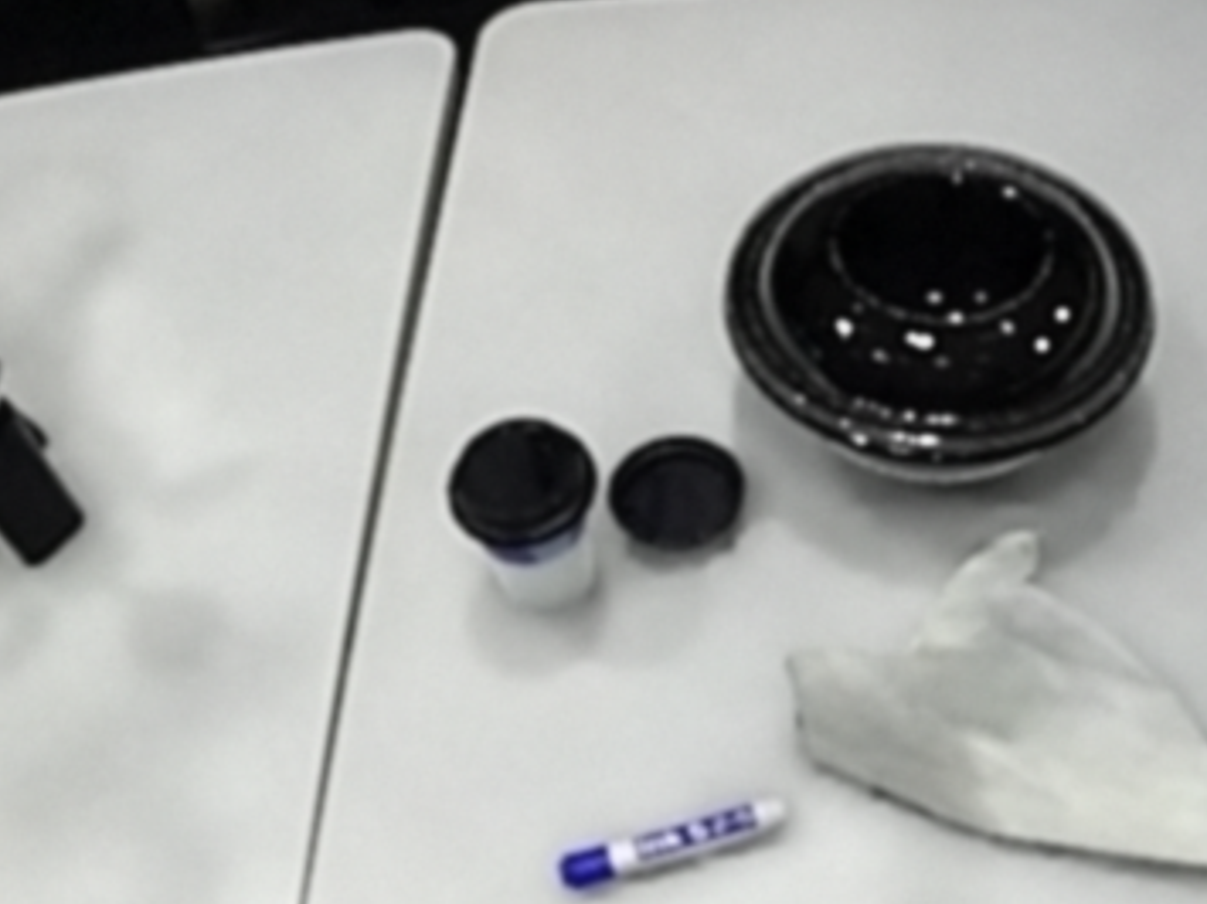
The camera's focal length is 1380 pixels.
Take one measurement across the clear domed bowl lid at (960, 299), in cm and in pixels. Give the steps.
Physical span ≈ 25.1 cm
Endpoints: (724, 299), (1151, 299)
Span in pixels = 1151 - 724 = 427 px
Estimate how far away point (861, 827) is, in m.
0.674
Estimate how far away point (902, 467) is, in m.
0.757
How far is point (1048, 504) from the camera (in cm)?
78.0
